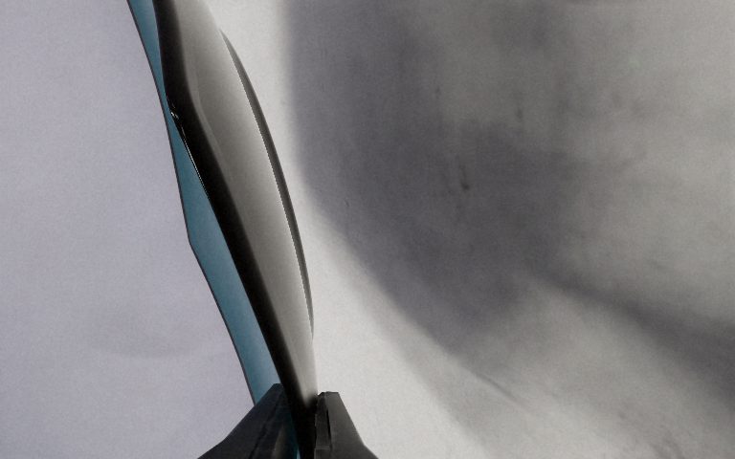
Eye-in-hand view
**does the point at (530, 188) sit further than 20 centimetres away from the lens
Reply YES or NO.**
NO.

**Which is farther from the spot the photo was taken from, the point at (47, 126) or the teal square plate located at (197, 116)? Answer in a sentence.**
Of the point at (47, 126) and the teal square plate located at (197, 116), the one sitting further away is the point at (47, 126).

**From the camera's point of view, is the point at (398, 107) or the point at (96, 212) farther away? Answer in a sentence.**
As for the point at (96, 212) and the point at (398, 107), the farther away is the point at (96, 212).

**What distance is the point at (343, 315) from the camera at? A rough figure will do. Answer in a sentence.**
The distance from the camera to the point at (343, 315) is 32 centimetres.

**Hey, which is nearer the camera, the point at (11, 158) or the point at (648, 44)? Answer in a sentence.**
Out of the point at (11, 158) and the point at (648, 44), closest to the camera is the point at (648, 44).

